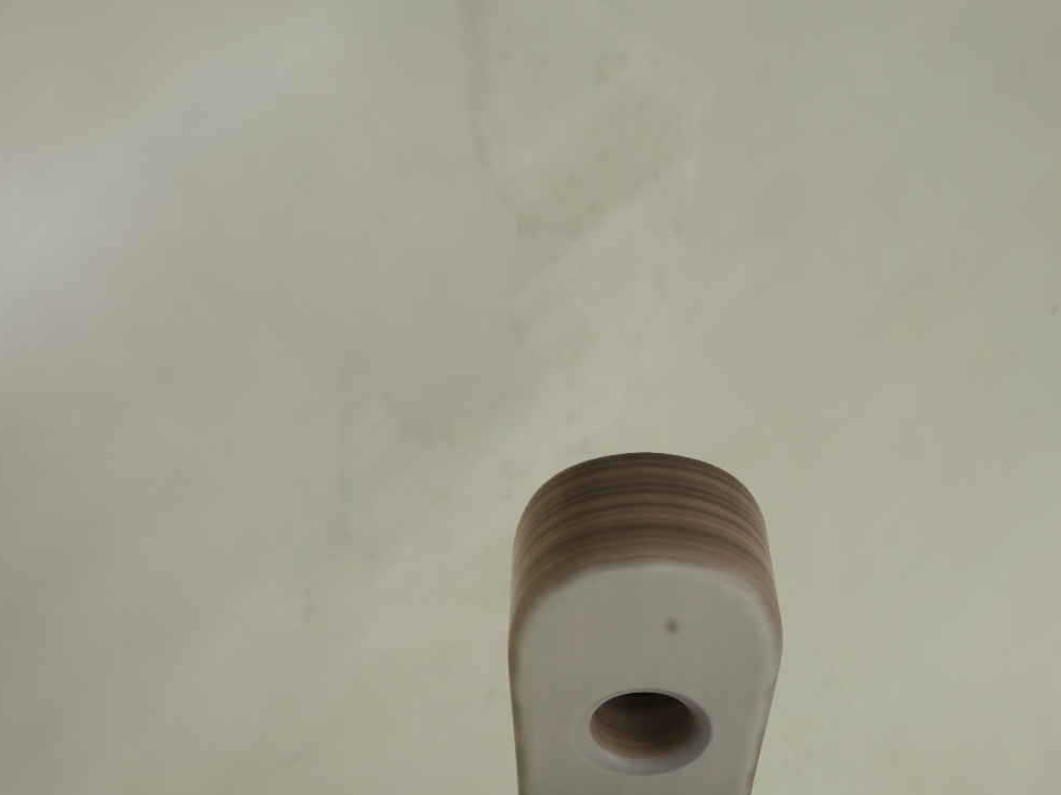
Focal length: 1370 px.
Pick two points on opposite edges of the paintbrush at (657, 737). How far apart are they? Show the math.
Physical size ~ 2.4 cm
Edge pixels: (514, 737), (763, 737)
Size in the image = 763 - 514 = 249 px
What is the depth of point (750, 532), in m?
0.122
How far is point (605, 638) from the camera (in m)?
0.121
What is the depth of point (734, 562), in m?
0.117
